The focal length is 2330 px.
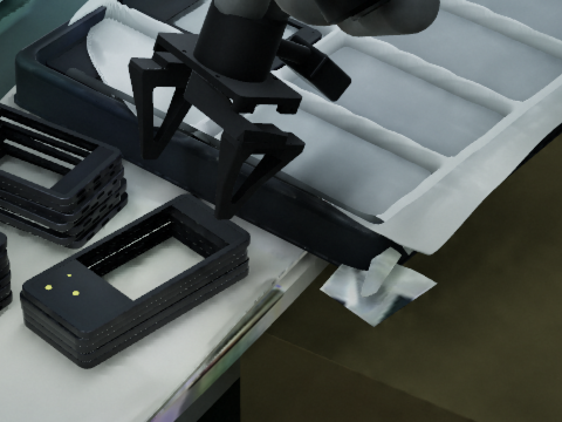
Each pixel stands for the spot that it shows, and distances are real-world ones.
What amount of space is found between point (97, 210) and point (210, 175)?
9.2 cm

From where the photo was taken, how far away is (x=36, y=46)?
6.230 ft

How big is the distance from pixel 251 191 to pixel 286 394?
0.727m

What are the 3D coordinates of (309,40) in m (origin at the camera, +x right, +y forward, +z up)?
(0.024, 1.916, 0.140)

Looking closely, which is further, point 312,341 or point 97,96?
point 312,341

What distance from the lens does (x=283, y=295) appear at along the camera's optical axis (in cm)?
173.6

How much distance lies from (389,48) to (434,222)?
232mm

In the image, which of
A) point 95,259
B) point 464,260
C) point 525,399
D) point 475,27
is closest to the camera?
point 95,259

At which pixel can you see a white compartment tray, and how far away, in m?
(480, 13), 1.946 m

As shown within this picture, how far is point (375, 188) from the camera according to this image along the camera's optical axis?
1.771m

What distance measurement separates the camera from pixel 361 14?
129.0 cm

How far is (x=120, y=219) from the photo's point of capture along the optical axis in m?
1.791

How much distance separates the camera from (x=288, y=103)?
1663 mm

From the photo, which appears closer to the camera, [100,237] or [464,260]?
[100,237]

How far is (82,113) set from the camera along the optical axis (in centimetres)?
185.8

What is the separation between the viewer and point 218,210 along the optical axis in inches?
66.03

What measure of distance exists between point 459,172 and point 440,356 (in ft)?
1.923

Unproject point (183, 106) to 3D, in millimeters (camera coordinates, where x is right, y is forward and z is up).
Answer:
(-73, 1741, 78)
